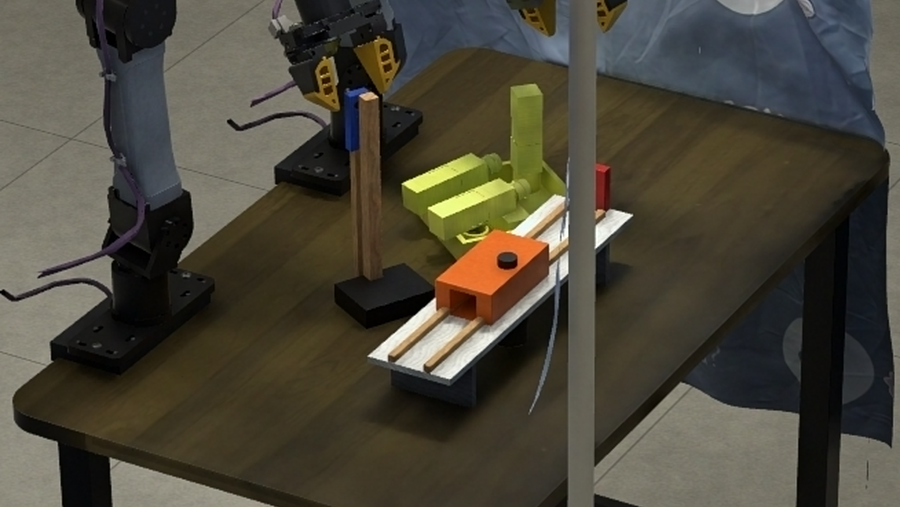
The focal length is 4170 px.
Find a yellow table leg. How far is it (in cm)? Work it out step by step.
Location: (472, 210)
Edge pixels: (429, 227), (529, 185)
Size in pixels = sqrt((529 - 429)^2 + (227 - 185)^2) = 108 px
True size: about 12.9 cm
Depth = focal length * true size / size in pixels = 4170 * 12.9 / 108 = 498.1 cm
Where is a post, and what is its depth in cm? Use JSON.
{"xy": [413, 292], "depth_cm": 458.0}
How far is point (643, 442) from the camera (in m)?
5.767
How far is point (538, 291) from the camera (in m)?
4.509
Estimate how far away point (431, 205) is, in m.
4.729
